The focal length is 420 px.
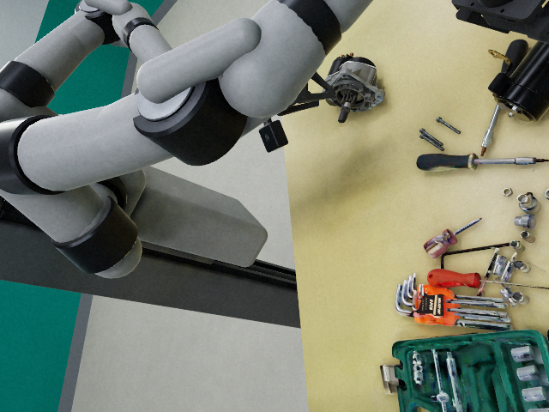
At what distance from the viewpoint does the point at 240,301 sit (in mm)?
915

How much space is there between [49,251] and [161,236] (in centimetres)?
17.4

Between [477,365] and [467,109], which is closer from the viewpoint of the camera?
[477,365]

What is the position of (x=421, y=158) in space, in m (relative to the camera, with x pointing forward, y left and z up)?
(0.647, -0.229, 0.074)

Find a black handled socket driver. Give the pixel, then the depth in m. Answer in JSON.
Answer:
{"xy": [425, 165], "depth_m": 0.640}

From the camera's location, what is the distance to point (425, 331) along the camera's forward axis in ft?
1.927

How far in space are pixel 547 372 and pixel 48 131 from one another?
57.4 centimetres

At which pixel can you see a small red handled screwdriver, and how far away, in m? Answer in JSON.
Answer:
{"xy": [435, 248], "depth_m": 0.587}

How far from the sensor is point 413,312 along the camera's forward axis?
23.42 inches

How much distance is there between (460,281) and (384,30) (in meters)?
0.530

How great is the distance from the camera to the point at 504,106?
55.1cm

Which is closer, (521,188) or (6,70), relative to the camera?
(521,188)

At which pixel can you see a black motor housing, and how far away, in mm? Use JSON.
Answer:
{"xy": [527, 79], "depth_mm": 522}

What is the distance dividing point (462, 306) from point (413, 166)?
238 mm

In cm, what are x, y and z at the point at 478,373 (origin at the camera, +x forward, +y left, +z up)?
(51.3, -25.1, -20.7)

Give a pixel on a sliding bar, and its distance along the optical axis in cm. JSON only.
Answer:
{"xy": [438, 397], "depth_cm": 52.2}

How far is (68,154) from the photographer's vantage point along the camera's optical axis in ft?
1.305

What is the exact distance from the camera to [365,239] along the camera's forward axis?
0.712 m

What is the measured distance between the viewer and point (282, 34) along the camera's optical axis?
318 millimetres

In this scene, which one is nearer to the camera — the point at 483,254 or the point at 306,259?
the point at 483,254

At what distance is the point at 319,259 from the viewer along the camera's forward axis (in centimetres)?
77.8
